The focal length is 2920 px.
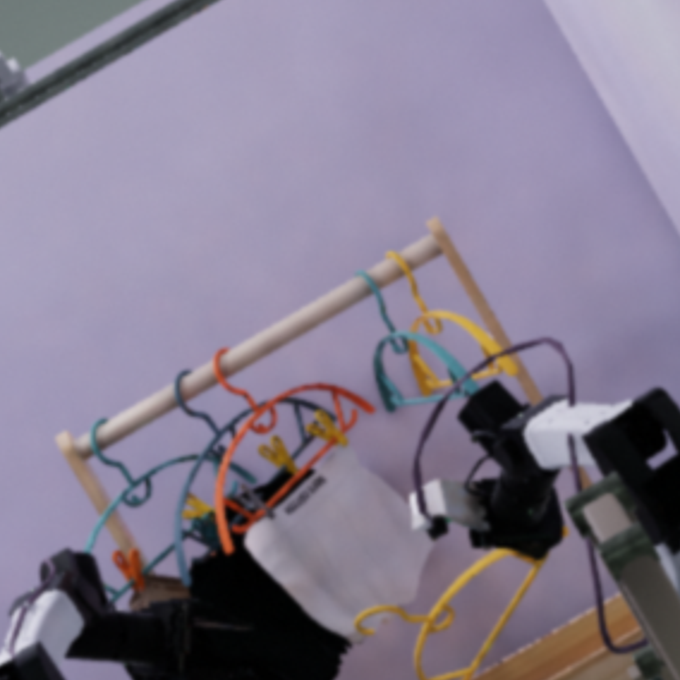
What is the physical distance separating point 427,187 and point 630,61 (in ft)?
1.46

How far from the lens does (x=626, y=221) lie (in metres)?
3.72

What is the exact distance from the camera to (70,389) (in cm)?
370.4

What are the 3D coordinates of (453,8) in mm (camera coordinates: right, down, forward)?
(144, -421, 3697)

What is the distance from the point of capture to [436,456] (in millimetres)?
3723

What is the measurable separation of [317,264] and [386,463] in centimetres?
26.9

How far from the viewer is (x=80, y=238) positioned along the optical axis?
12.125ft

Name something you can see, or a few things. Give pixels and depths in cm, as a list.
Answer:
- white underwear (353, 559): 353.9 cm
- empty teal hanger (451, 360): 337.1 cm

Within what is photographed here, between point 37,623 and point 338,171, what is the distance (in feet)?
2.98

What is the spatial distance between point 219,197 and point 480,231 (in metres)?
0.34

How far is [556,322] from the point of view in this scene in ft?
12.20

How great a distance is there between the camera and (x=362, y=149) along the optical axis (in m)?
3.70

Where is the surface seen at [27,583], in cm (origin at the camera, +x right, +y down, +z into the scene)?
(-39.8, 30.9, 371.3)

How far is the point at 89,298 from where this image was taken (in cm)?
369.9

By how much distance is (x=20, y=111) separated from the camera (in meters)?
2.62
